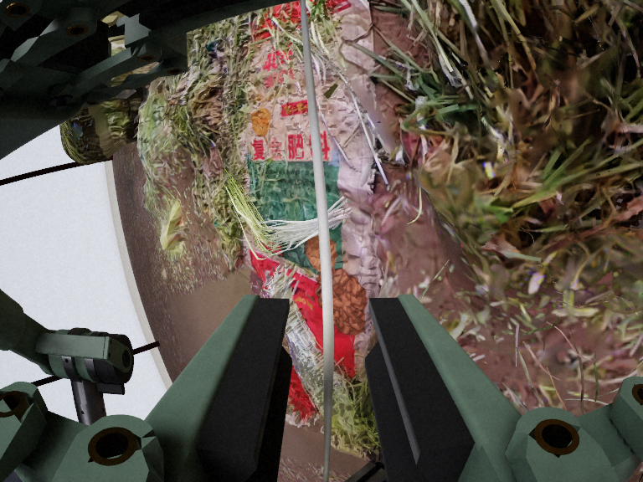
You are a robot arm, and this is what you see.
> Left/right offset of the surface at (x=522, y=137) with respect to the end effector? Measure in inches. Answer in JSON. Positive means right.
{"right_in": 8.2}
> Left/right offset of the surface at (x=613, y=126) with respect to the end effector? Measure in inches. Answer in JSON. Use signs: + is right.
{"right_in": 10.2}
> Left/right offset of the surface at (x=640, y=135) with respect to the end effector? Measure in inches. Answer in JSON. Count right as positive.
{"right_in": 11.5}
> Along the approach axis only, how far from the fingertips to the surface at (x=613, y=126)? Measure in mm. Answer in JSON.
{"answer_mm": 134}
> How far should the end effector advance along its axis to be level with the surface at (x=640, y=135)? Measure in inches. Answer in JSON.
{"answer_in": 4.9}
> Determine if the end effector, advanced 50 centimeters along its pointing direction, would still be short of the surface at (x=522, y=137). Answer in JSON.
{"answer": false}
